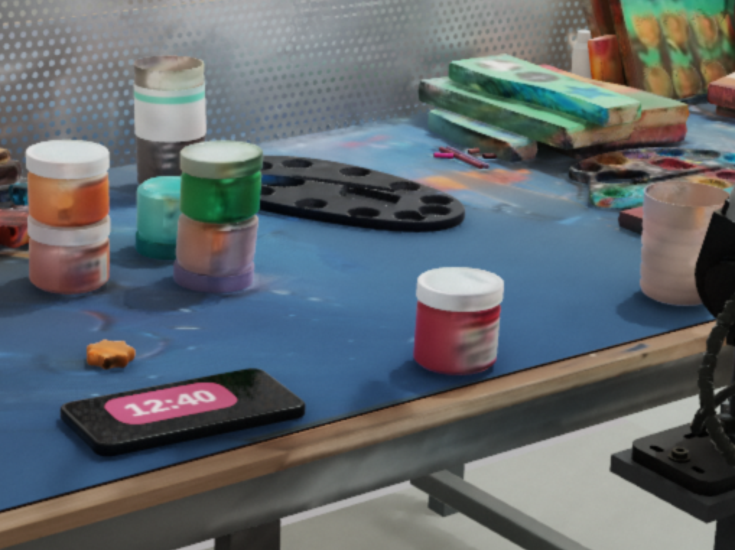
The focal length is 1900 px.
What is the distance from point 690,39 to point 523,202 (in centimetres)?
46.6

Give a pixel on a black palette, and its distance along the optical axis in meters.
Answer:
(358, 208), 1.655 meters

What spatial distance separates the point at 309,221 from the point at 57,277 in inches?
10.93

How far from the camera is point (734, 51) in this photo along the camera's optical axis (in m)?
2.123

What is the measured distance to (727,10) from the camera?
83.80 inches

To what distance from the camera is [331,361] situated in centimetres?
135.1

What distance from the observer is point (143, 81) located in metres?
1.668

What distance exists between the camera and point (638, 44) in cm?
203.6

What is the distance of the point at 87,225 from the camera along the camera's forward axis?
1.449 m

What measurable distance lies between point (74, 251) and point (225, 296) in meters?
0.122

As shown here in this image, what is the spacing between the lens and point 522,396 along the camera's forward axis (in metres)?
1.329

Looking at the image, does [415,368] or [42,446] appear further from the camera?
[415,368]

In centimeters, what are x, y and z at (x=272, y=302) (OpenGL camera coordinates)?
(-7.3, -2.1, -145.8)

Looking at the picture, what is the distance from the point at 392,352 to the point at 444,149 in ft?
1.706

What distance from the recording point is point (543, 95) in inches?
73.37

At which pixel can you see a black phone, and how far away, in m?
[123, 428], 1.209 m

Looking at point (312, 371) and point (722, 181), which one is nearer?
point (312, 371)

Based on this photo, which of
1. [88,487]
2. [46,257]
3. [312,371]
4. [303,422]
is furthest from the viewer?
[46,257]

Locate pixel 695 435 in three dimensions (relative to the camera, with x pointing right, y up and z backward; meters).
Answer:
(0.206, -0.101, -1.214)
